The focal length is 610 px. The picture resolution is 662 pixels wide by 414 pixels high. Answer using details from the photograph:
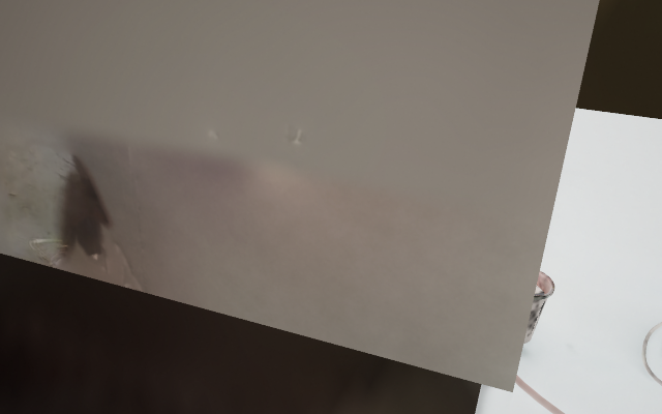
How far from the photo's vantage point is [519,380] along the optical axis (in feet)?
6.496

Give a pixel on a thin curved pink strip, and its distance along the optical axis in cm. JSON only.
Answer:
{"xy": [528, 387], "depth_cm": 195.0}

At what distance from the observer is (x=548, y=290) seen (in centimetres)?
216.1

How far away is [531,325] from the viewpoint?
2.153 m

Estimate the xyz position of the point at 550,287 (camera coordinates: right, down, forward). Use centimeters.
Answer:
(77.7, 28.3, 214.7)

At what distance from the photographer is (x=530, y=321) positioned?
2139 millimetres

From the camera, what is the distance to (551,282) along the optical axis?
2.163 meters

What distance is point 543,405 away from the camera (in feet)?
6.212

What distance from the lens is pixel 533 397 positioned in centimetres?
192.7

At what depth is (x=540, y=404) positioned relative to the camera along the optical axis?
1.905 meters
